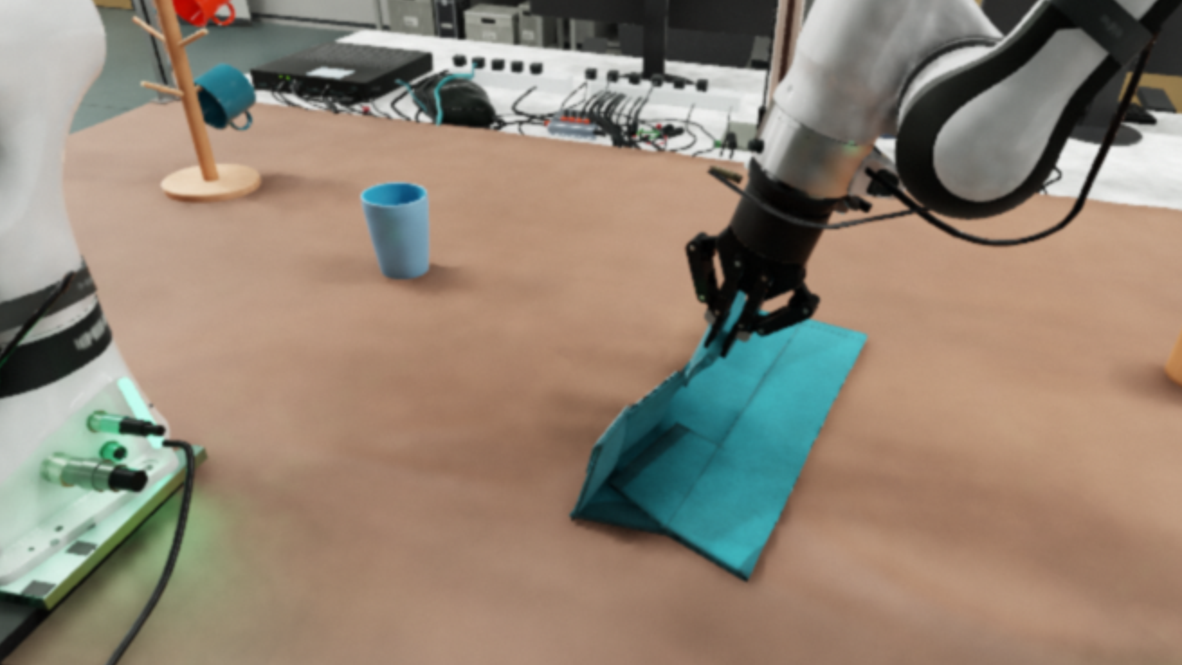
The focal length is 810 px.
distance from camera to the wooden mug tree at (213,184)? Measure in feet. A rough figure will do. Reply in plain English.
The camera is separated from the wooden mug tree at (213,184) by 4 ft.
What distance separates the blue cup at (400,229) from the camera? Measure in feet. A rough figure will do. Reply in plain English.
The camera is separated from the blue cup at (400,229) by 3 ft.
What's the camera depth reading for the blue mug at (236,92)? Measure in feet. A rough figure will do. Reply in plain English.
In camera coordinates, the blue mug at (236,92) has a depth of 4 ft.
